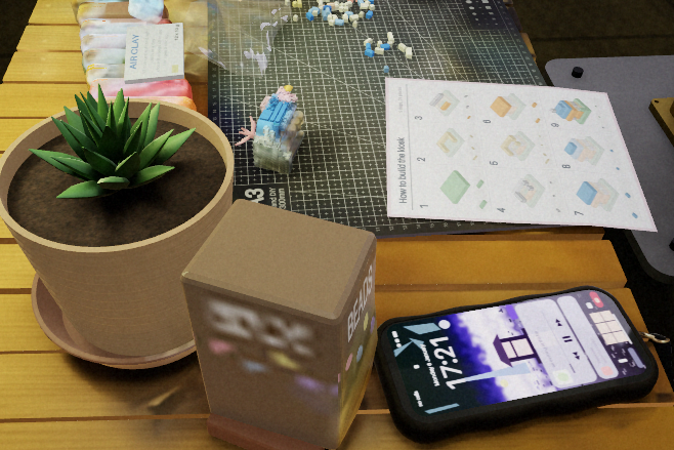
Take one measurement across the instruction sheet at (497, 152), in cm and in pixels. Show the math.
Real span ~ 19.8 cm
Opposite edges: (386, 146), (630, 160)
Span in the image = sqrt((630 - 386)**2 + (160 - 146)**2) = 244 px
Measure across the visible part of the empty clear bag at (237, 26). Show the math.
Real span ~ 8.8 cm
Opposite edges: (190, 4), (272, 43)
Span in the image = sqrt((272 - 190)**2 + (43 - 4)**2) = 91 px
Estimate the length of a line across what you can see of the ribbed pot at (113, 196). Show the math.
Real span ~ 13.8 cm
Opposite edges: (73, 325), (138, 98)
Span in the image = sqrt((138 - 73)**2 + (325 - 98)**2) = 236 px
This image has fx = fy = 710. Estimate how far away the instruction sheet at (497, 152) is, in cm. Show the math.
Depth = focal length * real span / span in the image = 710 * 19.8 / 244 = 57.6 cm
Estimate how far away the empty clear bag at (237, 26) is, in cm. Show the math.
Depth = focal length * real span / span in the image = 710 * 8.8 / 91 = 68.7 cm
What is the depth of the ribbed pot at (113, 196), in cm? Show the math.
Depth = focal length * real span / span in the image = 710 * 13.8 / 236 = 41.5 cm
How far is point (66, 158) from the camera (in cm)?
35.5
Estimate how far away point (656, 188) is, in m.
0.929
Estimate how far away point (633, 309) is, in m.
0.476
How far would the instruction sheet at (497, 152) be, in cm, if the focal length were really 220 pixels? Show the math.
Depth = focal length * real span / span in the image = 220 * 19.8 / 244 = 17.9 cm
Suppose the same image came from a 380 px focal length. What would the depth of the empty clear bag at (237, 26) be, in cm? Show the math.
Depth = focal length * real span / span in the image = 380 * 8.8 / 91 = 36.7 cm
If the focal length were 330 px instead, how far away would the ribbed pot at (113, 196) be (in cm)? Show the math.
Depth = focal length * real span / span in the image = 330 * 13.8 / 236 = 19.3 cm
